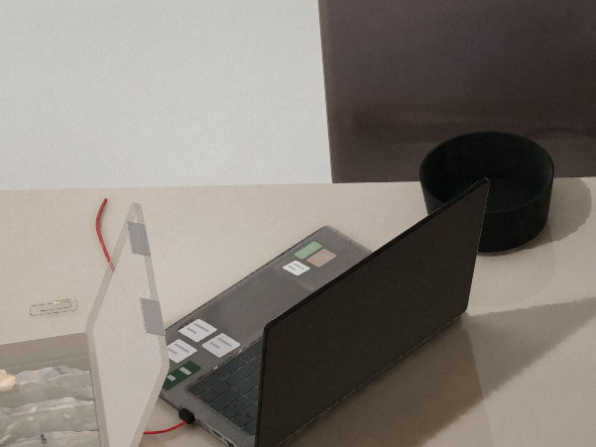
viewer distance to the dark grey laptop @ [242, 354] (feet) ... 8.4
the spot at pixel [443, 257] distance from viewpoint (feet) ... 8.1
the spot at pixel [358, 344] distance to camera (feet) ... 8.0
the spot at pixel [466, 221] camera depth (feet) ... 8.1
